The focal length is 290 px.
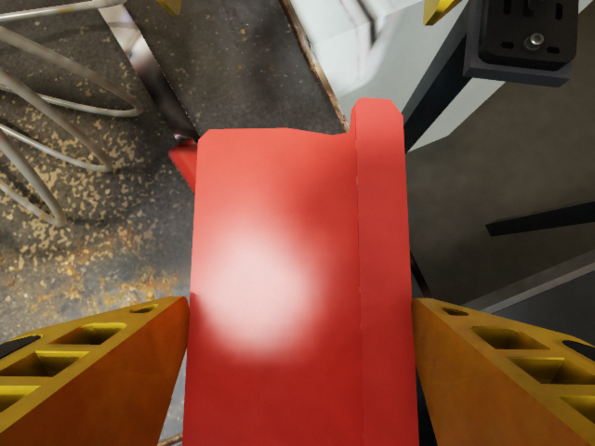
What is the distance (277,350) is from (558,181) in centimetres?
147.3

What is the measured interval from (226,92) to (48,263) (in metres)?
0.218

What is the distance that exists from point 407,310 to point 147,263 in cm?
22.7

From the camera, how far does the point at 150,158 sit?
26.0cm

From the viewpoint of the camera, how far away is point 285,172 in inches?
3.93

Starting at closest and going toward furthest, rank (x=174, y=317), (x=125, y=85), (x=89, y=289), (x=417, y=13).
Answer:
(x=174, y=317), (x=89, y=289), (x=125, y=85), (x=417, y=13)

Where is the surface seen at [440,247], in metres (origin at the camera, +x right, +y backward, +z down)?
(0.553, -1.115, 0.096)

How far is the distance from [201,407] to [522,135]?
1481mm

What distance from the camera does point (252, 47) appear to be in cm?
27.0

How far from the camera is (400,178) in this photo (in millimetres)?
96

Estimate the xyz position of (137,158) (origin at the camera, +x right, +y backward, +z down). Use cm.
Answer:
(-14.5, -26.1, -5.9)

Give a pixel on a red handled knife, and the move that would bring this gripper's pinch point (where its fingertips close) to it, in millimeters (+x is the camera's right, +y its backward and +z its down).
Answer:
(114, 19), offset (-177, -184, -226)

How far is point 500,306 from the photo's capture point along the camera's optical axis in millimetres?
230

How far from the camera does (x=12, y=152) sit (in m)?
0.137

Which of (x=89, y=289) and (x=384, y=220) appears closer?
(x=384, y=220)

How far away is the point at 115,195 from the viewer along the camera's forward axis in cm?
25.7

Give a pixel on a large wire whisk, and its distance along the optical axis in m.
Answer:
(57,210), 0.179 m

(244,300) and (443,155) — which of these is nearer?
(244,300)

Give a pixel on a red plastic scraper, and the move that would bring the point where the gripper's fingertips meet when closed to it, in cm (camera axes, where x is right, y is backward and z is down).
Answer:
[295, 371], offset (-0.1, 0.3, 1.8)

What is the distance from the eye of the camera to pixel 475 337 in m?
0.063
